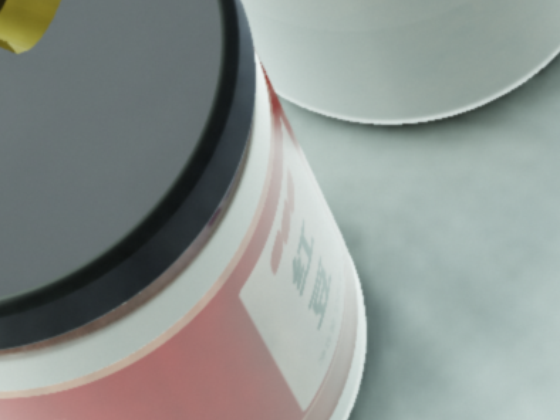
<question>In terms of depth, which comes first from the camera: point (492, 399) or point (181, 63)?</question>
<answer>point (181, 63)</answer>
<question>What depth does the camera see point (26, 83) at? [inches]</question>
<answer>about 20.0 in</answer>
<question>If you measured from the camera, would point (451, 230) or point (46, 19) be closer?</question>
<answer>point (46, 19)</answer>
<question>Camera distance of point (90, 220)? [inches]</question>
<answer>about 19.5 in</answer>
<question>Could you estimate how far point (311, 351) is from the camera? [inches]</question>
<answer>about 22.4 in</answer>
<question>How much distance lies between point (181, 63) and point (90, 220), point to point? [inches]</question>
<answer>about 1.1 in</answer>
